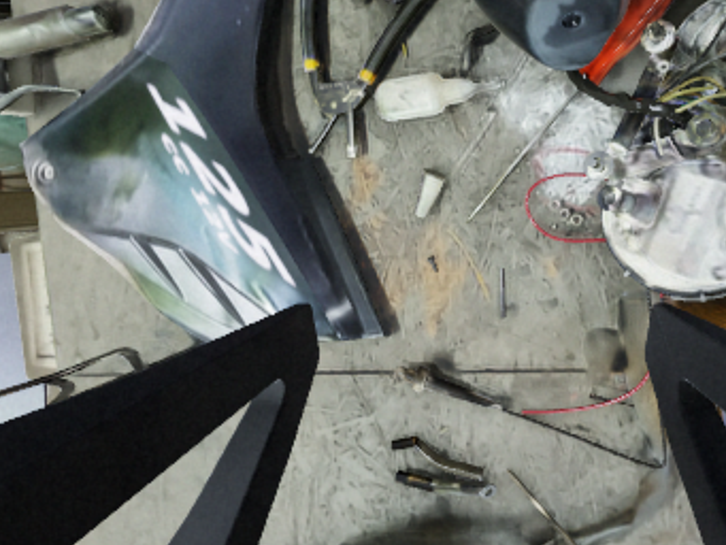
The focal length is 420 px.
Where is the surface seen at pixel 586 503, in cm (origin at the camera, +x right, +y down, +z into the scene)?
(18.9, 18.7, 34.4)

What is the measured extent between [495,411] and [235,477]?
1.077 ft

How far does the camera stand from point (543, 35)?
8.37 inches

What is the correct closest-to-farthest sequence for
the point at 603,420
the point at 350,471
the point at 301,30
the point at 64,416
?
the point at 64,416
the point at 603,420
the point at 301,30
the point at 350,471

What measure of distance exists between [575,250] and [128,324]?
479mm

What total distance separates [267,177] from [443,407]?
9.99 inches

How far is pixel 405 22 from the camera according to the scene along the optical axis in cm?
32.1

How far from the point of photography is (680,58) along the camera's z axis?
0.657ft

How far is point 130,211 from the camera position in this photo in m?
0.45

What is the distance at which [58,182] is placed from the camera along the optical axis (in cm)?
48.4

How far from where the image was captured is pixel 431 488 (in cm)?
39.7

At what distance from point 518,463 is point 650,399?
0.408ft

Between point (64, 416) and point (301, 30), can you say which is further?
point (301, 30)

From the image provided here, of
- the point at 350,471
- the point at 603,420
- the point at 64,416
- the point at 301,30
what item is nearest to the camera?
the point at 64,416

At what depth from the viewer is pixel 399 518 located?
438 millimetres

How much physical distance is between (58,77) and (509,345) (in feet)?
1.85

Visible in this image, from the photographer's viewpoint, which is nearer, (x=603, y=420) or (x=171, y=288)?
(x=603, y=420)

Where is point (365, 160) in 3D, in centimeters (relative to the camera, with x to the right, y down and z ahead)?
(0.9, -10.2, 37.8)

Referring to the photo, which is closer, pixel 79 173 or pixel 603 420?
pixel 603 420

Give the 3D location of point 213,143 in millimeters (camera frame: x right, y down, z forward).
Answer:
(-116, -115, 396)

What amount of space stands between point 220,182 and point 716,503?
15.60 inches

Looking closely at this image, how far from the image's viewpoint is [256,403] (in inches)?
3.45

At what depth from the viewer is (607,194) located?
20.7cm
